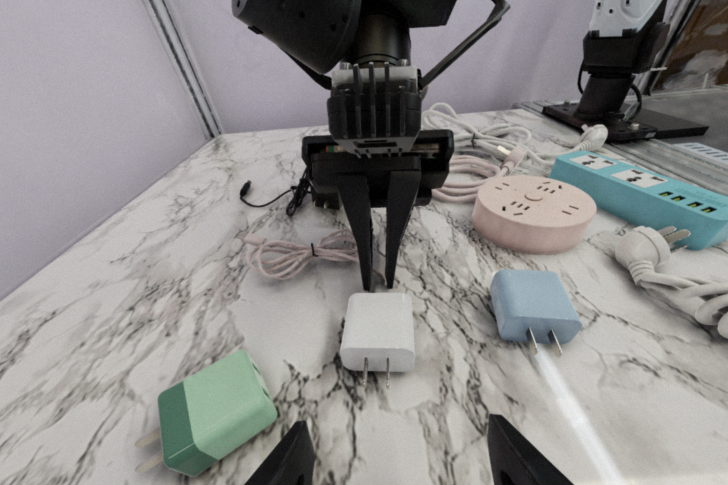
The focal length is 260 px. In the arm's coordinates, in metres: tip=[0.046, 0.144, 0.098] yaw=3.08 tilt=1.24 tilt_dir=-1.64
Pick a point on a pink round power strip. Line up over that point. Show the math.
Pink round power strip: at (500, 210)
Where the gripper would land: (400, 466)
Offset right in the image ≈ 0.104 m
Offset up in the image ≈ 0.182 m
Image right, in the arm's axes = (cos(yaw), sin(yaw)) = (cos(3.08), sin(3.08)) = (-0.998, 0.062)
Image up, in the arm's axes = (-sin(yaw), cos(yaw)) = (-0.062, -0.998)
Move = offset right × image right + offset up × image up = 0.104 × (-0.998, 0.062) + 0.182 × (-0.062, -0.998) = (-0.115, -0.175) m
New position = tip + move = (0.046, 0.144) + (-0.115, -0.175) = (-0.069, -0.031) m
Length of the move = √((-0.115)² + (-0.175)²) = 0.209 m
Lined up already (within 0.02 m)? 0.209 ≥ 0.02, so no
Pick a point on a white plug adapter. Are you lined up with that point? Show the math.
White plug adapter: at (371, 336)
Where the gripper would land: (400, 466)
Offset right in the image ≈ -0.012 m
Offset up in the image ≈ 0.055 m
Image right, in the arm's axes = (cos(yaw), sin(yaw)) = (cos(3.08), sin(3.08)) = (-0.998, 0.062)
Image up, in the arm's axes = (-sin(yaw), cos(yaw)) = (-0.062, -0.998)
Move = offset right × image right + offset up × image up = -0.012 × (-0.998, 0.062) + 0.055 × (-0.062, -0.998) = (0.009, -0.056) m
New position = tip + move = (0.046, 0.144) + (0.009, -0.056) = (0.055, 0.088) m
Length of the move = √(0.009² + (-0.056)²) = 0.057 m
Lined up (within 0.02 m)? 0.057 ≥ 0.02, so no
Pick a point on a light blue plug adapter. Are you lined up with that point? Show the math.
Light blue plug adapter: at (519, 298)
Where the gripper would land: (400, 466)
Offset right in the image ≈ 0.081 m
Offset up in the image ≈ 0.080 m
Image right, in the arm's axes = (cos(yaw), sin(yaw)) = (cos(3.08), sin(3.08)) = (-0.998, 0.062)
Image up, in the arm's axes = (-sin(yaw), cos(yaw)) = (-0.062, -0.998)
Move = offset right × image right + offset up × image up = 0.081 × (-0.998, 0.062) + 0.080 × (-0.062, -0.998) = (-0.086, -0.075) m
New position = tip + move = (0.046, 0.144) + (-0.086, -0.075) = (-0.040, 0.069) m
Length of the move = √((-0.086)² + (-0.075)²) = 0.114 m
Lined up (within 0.02 m)? 0.114 ≥ 0.02, so no
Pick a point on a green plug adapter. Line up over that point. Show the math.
Green plug adapter: at (234, 403)
Where the gripper would land: (400, 466)
Offset right in the image ≈ -0.080 m
Offset up in the image ≈ 0.022 m
Image right, in the arm's axes = (cos(yaw), sin(yaw)) = (cos(3.08), sin(3.08)) = (-0.998, 0.062)
Image up, in the arm's axes = (-sin(yaw), cos(yaw)) = (-0.062, -0.998)
Move = offset right × image right + offset up × image up = -0.080 × (-0.998, 0.062) + 0.022 × (-0.062, -0.998) = (0.078, -0.027) m
New position = tip + move = (0.046, 0.144) + (0.078, -0.027) = (0.124, 0.117) m
Length of the move = √(0.078² + (-0.027)²) = 0.083 m
Lined up already (within 0.02 m)? 0.083 ≥ 0.02, so no
